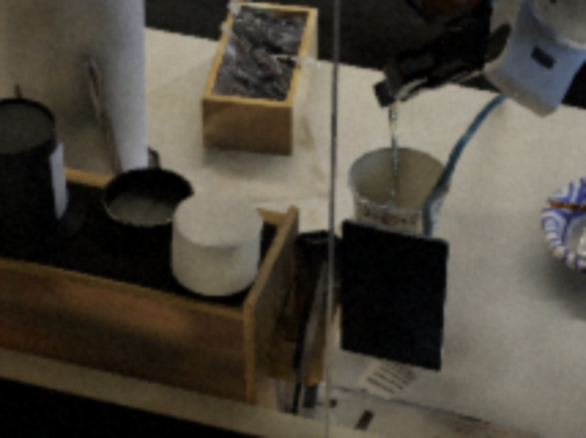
Q: How far off is the black cylinder at 45,203 from whoever took this picture, in cm? Roughly is fine.
A: 123 centimeters
Q: So how far away from us is pixel 110,50 in this picture, in cm? Roughly is fine.
A: 142 centimeters
Q: Quick one: depth of the wooden organizer at 135,294, in cm? Roughly is fine.
A: 121 centimeters
